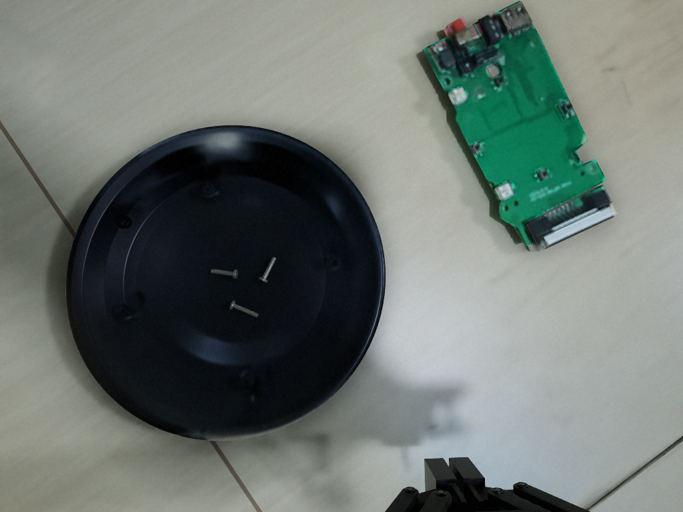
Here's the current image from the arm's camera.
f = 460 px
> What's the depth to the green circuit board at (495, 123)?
about 230 millimetres
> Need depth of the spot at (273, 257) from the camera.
about 226 millimetres
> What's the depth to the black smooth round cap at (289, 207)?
about 230 millimetres
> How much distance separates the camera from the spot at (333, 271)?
about 229 millimetres
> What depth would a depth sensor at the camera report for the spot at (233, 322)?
about 227 millimetres
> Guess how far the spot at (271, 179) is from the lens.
about 229 millimetres
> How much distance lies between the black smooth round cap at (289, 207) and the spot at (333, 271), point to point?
about 39 millimetres
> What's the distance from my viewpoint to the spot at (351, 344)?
about 219 millimetres
